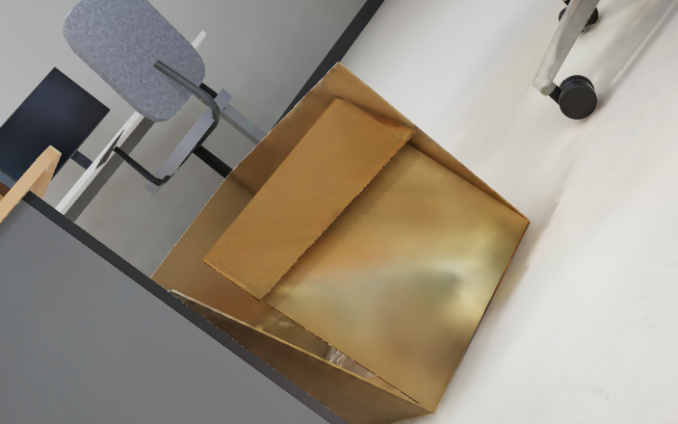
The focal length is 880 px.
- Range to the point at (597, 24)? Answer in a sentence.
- The point at (597, 24) is at a depth of 1.72 m.
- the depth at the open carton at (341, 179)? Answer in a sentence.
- The z-distance from the camera to the open carton at (341, 179) is 1.25 m.
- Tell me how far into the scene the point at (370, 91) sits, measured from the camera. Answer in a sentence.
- The point at (370, 91) sits 1.30 m from the camera.
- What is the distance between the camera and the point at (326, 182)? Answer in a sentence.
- The camera is separated from the point at (326, 182) by 1.24 m.
